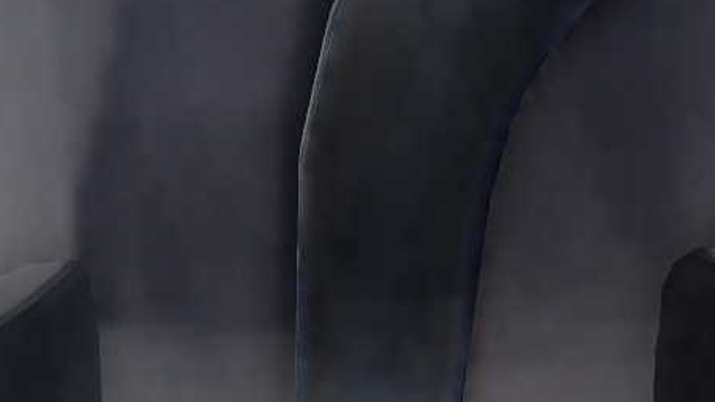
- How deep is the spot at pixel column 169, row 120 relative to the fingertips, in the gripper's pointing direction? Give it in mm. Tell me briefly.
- It's 6mm.
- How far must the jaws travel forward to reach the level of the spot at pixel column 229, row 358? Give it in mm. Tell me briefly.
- Approximately 6mm.
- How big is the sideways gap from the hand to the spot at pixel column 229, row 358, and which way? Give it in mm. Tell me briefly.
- Looks like 14mm to the left.
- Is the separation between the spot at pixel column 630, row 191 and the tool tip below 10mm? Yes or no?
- no
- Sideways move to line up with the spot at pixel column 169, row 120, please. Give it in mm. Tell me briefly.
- Roughly 18mm to the left for the spot at pixel column 169, row 120.
